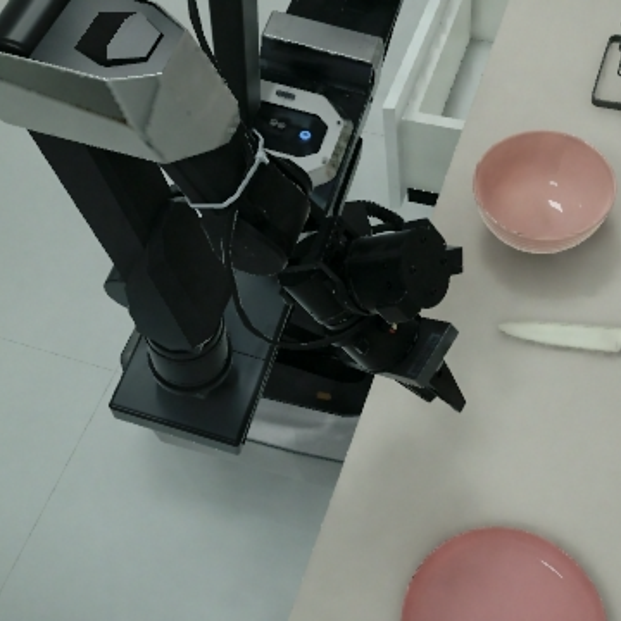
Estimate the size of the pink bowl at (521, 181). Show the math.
Actual size ≈ 15.0 cm
Edges: (483, 220), (606, 158)
Size in the image = √((606 - 483)² + (220 - 158)²) = 138 px
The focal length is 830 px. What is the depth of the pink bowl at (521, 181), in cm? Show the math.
Depth = focal length · actual size / size in the image = 830 · 15.0 / 138 = 90.2 cm
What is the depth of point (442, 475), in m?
0.79
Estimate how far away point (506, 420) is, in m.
0.81
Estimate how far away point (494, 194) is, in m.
0.92
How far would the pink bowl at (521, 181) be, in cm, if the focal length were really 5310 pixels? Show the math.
Depth = focal length · actual size / size in the image = 5310 · 15.0 / 138 = 577.2 cm
